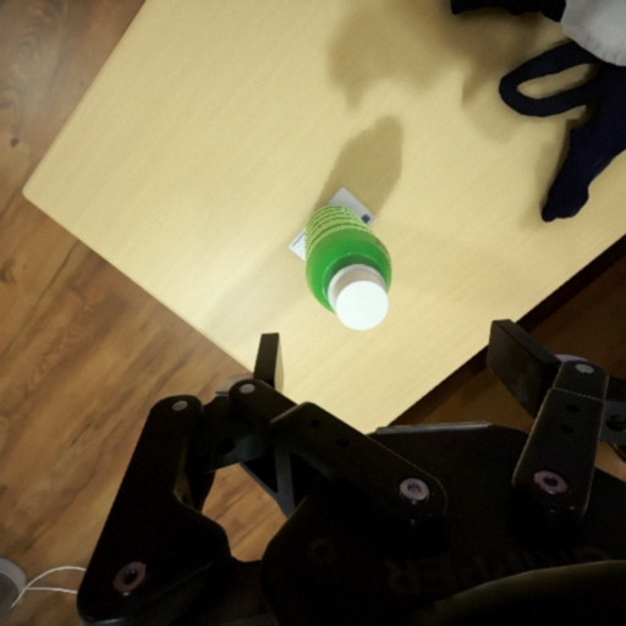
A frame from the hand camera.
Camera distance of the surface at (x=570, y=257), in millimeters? 430 mm
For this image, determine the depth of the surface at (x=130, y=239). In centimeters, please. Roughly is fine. 41 cm
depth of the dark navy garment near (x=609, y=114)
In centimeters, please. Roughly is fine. 34 cm
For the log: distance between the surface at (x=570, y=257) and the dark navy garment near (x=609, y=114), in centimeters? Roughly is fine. 15 cm
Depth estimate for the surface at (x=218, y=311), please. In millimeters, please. 443 mm
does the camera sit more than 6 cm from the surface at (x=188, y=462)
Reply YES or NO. YES
